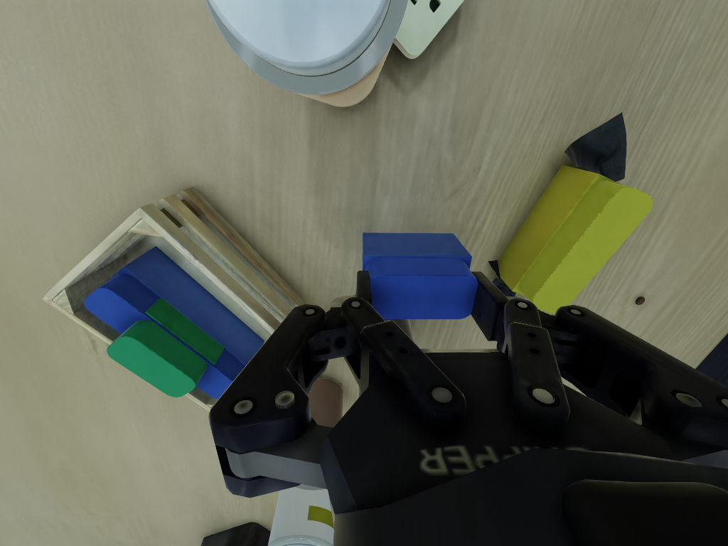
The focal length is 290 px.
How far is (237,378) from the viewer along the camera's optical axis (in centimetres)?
8.2

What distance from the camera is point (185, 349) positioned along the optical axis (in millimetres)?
218

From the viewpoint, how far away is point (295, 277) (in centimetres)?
26.4

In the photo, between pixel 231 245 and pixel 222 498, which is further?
pixel 222 498

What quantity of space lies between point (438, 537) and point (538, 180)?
24.9 centimetres

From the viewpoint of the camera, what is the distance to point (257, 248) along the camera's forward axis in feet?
0.82

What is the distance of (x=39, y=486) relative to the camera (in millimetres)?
418

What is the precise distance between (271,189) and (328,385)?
20.6 centimetres

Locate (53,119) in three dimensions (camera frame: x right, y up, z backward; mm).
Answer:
(-213, 106, -202)

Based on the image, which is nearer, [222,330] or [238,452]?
[238,452]

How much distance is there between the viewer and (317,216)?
23.8 cm

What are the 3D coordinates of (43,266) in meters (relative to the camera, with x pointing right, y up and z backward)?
(-0.278, 0.006, -0.255)

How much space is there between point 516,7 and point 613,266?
0.22 meters

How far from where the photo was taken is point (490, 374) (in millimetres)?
88

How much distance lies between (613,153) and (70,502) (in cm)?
78.9

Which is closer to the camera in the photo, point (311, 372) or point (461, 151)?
point (311, 372)

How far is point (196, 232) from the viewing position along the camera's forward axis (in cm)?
20.2

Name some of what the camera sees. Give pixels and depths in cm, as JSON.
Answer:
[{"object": "blue toy block", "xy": [419, 286], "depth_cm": 15.3}, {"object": "green toy block", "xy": [166, 364], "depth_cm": 20.3}]
